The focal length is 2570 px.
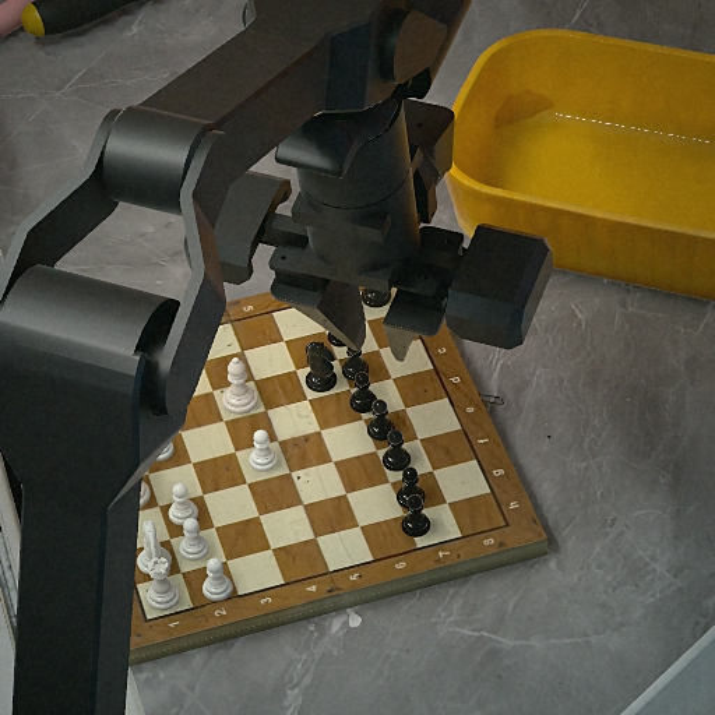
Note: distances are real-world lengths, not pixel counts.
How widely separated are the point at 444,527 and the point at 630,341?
0.628 feet

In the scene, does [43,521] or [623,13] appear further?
[623,13]

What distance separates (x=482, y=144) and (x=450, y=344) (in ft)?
0.594

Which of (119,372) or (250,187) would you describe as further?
(250,187)

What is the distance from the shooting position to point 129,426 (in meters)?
1.002

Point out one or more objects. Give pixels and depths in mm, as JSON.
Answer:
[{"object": "white pawn", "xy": [194, 541], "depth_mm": 1400}, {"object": "black pawn", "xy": [390, 458], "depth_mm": 1442}]

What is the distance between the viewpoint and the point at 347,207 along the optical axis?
126.7 centimetres

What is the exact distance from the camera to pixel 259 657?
1374 mm

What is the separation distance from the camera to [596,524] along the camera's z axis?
142.9 centimetres

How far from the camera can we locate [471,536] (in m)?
1.408

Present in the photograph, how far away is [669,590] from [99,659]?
0.428 meters

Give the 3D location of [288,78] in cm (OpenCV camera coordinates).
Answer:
(-3.0, -12.0, 111.0)

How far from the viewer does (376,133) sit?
1.229 metres

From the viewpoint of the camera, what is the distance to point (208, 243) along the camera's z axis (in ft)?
3.396

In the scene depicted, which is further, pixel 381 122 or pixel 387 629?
pixel 387 629

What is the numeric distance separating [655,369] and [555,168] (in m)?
0.187

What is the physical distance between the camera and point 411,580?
1.394 metres

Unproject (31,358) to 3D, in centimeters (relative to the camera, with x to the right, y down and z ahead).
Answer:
(-12.7, 0.0, 100.6)
